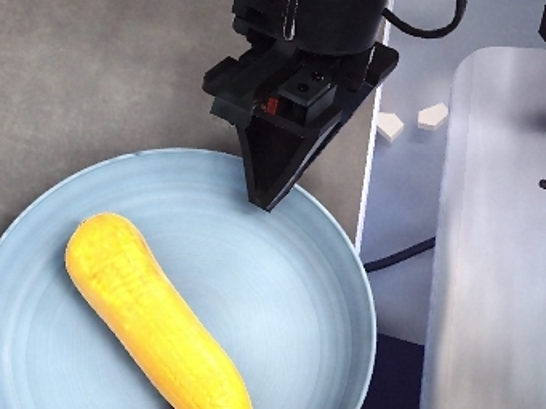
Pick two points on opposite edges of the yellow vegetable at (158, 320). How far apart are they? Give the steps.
Physical span ≈ 3.7 cm
Edge pixels: (123, 346), (185, 302)
Span in pixels = √((185 − 123)² + (346 − 302)²) = 76 px
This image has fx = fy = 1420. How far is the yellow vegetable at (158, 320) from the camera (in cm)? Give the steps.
Depth = focal length × physical span / span in pixels = 1420 × 3.7 / 76 = 69.1 cm
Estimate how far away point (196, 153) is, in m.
0.72
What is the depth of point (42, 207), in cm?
72.0
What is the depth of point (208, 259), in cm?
71.6
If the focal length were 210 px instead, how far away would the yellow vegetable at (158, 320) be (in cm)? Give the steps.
Depth = focal length × physical span / span in pixels = 210 × 3.7 / 76 = 10.2 cm
